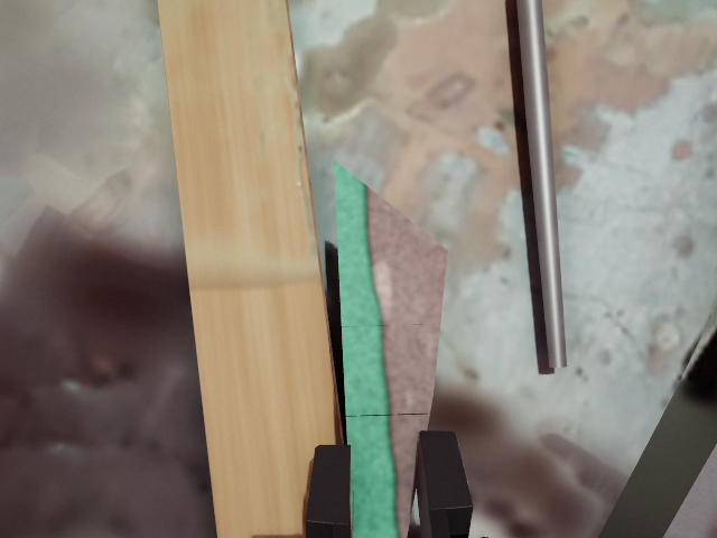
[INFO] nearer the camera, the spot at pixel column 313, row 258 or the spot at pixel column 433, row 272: the spot at pixel column 433, row 272
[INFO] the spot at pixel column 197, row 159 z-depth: 0.176 m
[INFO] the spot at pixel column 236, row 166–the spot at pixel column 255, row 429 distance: 0.073 m
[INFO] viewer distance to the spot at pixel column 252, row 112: 0.176 m
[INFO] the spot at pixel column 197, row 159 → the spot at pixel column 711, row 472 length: 0.660 m
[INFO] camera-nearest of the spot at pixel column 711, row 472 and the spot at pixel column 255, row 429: the spot at pixel column 255, row 429
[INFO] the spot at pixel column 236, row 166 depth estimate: 0.175 m
